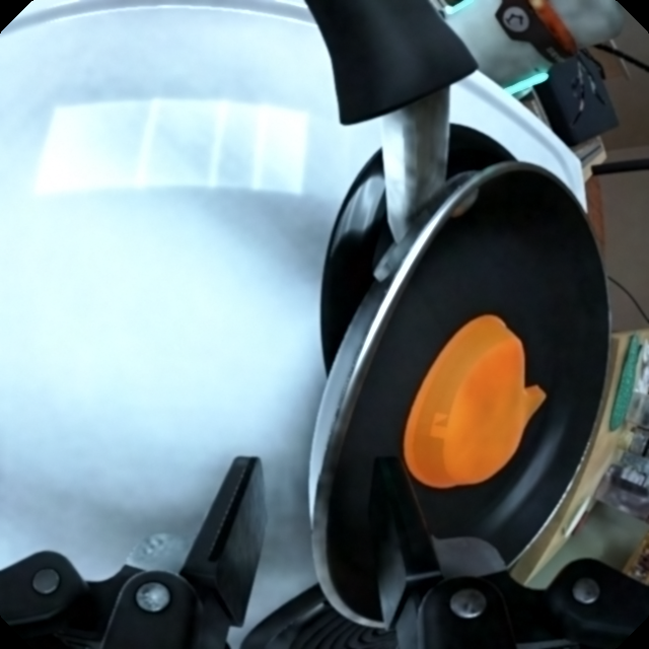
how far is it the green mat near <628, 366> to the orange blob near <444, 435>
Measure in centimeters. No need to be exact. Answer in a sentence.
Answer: Measured point to point, the green mat near <628, 366> and the orange blob near <444, 435> are 53 centimeters apart.
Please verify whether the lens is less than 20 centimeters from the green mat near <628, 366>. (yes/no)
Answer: No.
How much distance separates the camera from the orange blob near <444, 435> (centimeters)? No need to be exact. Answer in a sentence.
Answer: Relative to the camera, the orange blob near <444, 435> sits at a depth of 10 centimeters.
